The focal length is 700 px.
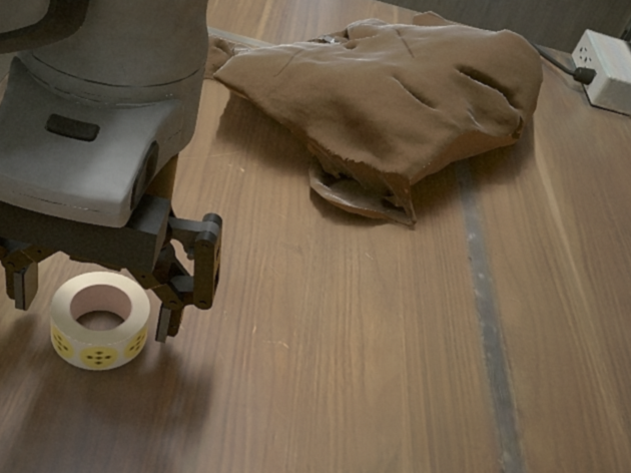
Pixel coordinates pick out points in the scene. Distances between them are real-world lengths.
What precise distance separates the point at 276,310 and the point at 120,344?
5.08 inches

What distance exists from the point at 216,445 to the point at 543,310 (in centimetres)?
31.7

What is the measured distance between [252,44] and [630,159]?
474 millimetres

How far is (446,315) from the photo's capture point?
0.573 m

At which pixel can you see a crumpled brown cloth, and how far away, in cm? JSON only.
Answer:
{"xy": [398, 101], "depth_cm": 61.5}

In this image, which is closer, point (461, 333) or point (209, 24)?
point (461, 333)

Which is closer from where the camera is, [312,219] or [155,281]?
[155,281]

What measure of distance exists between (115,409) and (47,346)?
66 millimetres

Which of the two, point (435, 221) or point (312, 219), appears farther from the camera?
point (435, 221)

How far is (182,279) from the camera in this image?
442 mm

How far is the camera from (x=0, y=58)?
2.169m

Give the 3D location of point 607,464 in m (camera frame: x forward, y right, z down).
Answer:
(0.502, 0.211, 0.164)

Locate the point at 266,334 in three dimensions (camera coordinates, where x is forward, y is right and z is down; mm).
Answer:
(513, -36, 72)

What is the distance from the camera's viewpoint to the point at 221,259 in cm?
55.7

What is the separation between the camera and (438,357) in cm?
53.7

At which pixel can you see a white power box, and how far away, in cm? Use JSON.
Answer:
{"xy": [592, 53], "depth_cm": 95.0}

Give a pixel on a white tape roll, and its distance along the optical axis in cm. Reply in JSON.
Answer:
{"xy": [63, 313], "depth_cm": 45.0}

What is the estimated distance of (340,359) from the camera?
513 mm

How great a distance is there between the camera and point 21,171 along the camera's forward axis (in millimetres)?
283

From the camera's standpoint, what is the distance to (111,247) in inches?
12.40
